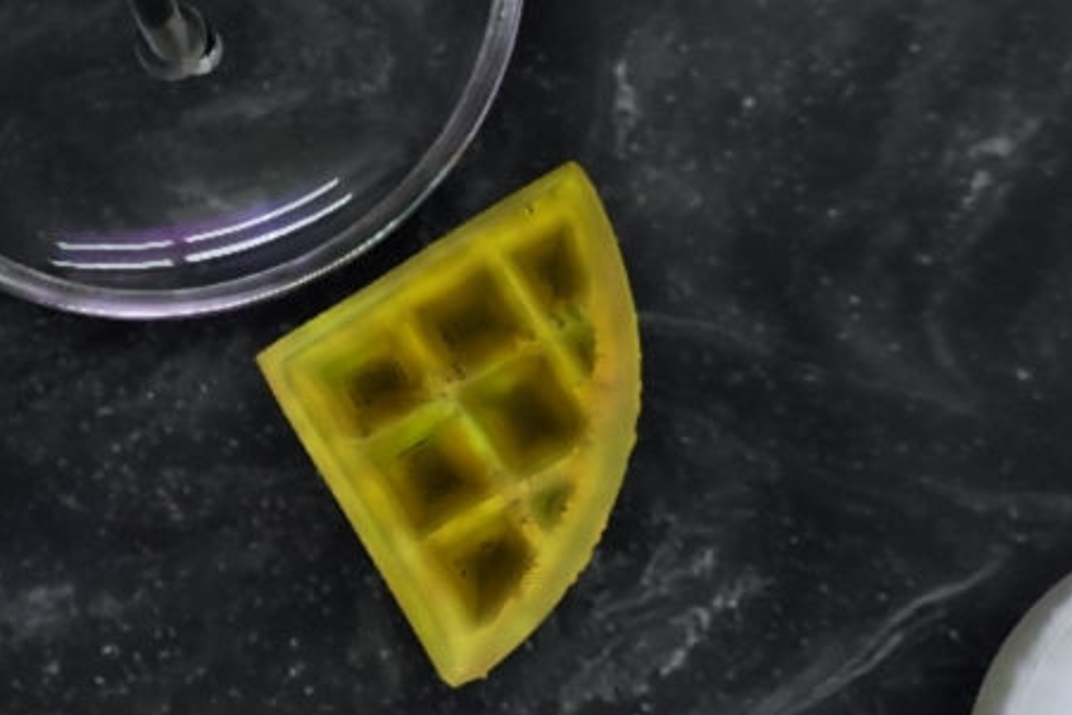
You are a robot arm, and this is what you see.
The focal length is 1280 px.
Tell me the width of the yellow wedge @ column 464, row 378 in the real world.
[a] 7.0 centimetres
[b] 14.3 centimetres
a
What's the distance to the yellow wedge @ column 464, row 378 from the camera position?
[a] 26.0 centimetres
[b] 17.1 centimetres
a
